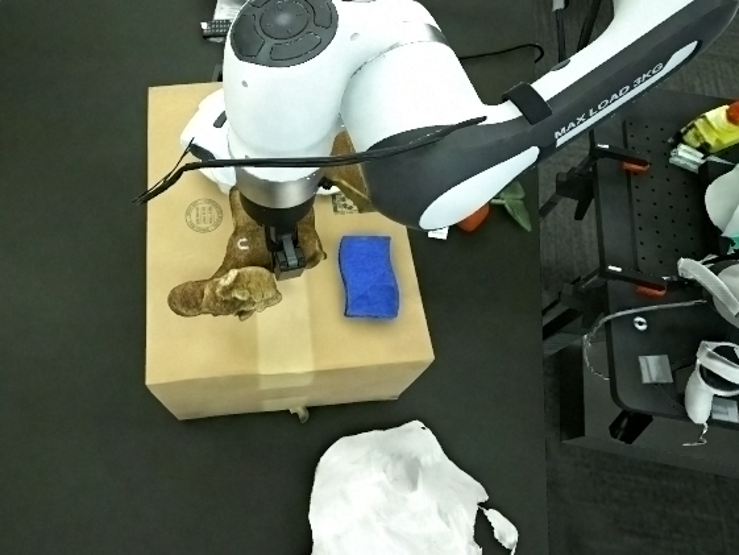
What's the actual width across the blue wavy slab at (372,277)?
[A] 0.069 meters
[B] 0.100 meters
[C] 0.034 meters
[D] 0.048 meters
[A] 0.069 meters

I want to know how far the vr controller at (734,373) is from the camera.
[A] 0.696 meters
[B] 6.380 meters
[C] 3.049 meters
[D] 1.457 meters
[A] 0.696 meters

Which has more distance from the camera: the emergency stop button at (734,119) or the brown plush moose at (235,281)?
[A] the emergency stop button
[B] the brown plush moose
[A] the emergency stop button

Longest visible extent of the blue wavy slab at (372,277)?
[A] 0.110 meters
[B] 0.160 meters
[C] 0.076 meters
[A] 0.110 meters

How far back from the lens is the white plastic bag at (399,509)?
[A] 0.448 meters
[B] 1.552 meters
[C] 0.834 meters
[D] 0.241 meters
[C] 0.834 meters

